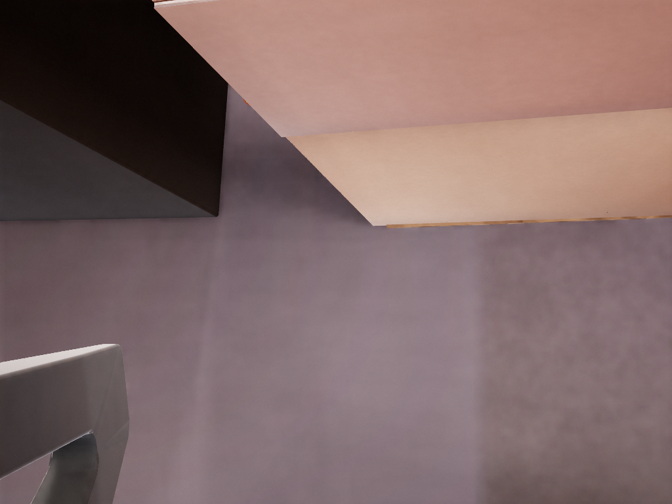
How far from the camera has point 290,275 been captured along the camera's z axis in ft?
4.164

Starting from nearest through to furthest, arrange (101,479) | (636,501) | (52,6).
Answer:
(101,479), (52,6), (636,501)

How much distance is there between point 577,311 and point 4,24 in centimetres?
83.2

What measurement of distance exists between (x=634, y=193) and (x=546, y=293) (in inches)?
8.32

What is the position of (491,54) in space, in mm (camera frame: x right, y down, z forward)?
(117, -150, 595)

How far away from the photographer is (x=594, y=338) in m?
1.127

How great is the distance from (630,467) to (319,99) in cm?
72.1

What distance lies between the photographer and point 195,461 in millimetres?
1255

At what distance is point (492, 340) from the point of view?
1165mm

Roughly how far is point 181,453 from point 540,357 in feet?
1.918

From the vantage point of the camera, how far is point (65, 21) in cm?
92.8

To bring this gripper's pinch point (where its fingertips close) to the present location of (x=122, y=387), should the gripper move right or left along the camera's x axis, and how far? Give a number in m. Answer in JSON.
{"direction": "left", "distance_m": 0.045}

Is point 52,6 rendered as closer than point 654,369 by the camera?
Yes

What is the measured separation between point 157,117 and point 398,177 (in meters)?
0.385

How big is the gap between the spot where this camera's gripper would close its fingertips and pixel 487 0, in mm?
455

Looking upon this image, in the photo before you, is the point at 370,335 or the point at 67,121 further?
the point at 370,335

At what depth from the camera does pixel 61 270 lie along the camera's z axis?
1.386 m

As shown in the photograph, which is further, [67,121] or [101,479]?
[67,121]

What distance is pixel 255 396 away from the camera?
4.093 ft

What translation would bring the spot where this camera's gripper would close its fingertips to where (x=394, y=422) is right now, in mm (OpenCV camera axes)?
(74, 238, 1070)

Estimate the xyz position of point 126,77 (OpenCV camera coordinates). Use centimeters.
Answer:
(-28.1, -23.3, 105.3)

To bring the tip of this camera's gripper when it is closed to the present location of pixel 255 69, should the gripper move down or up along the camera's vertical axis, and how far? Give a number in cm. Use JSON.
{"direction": "up", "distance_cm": 16.4}

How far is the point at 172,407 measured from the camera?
4.208 ft

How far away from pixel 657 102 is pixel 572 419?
1.880ft

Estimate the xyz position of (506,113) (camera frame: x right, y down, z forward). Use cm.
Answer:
(15.4, -12.5, 71.0)

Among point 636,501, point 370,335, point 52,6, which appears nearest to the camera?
point 52,6

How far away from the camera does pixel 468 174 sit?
0.943 m
